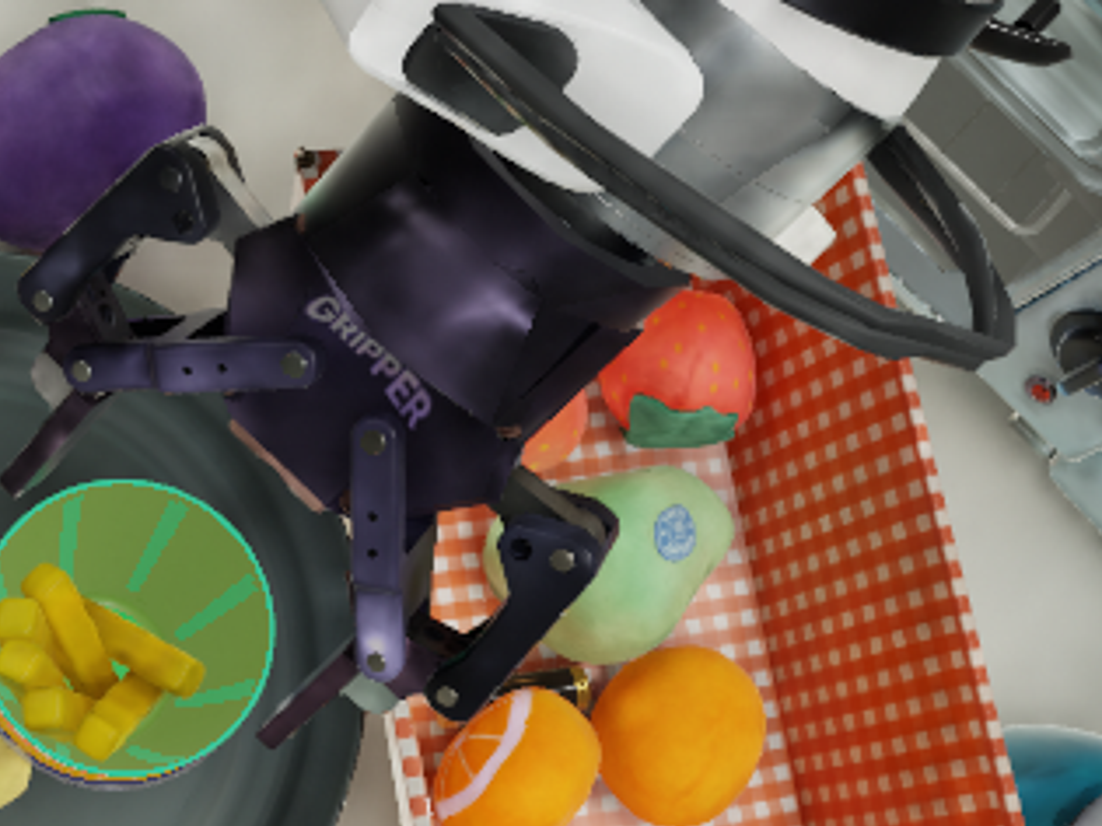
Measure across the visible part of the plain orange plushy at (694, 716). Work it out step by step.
Physical span: about 5.7 cm
Edge pixels: (615, 795), (743, 668)
Apparent span = sqrt((743 - 615)^2 + (795 - 668)^2) = 180 px
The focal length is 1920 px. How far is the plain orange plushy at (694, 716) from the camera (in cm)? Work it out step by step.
Depth = focal length * physical span / apparent span = 1920 * 5.7 / 180 = 60.8 cm
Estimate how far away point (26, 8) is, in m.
0.659
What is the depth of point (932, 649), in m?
0.574
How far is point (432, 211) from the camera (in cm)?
39.4
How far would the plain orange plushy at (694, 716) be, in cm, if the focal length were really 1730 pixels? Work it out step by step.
Depth = focal length * physical span / apparent span = 1730 * 5.7 / 180 = 54.8 cm
